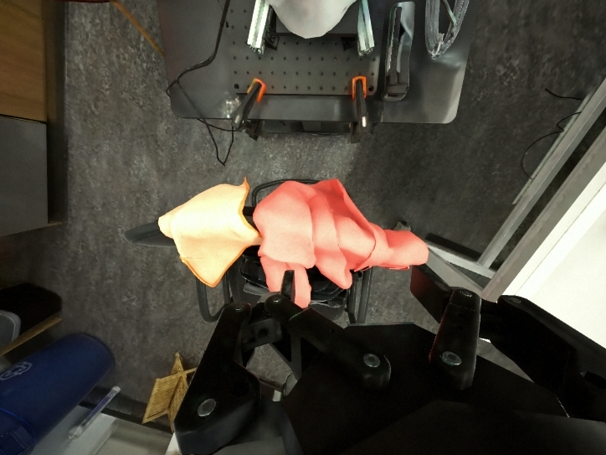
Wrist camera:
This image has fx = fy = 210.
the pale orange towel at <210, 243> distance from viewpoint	0.393 meters.
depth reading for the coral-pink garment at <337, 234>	0.317 meters.
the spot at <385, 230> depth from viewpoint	0.398 meters.
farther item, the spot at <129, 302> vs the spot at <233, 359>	The spot at <129, 302>.
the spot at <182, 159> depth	1.263 meters.
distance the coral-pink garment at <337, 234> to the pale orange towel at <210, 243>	0.238 meters.
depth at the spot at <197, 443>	0.054 meters.
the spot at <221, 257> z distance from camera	0.434 meters.
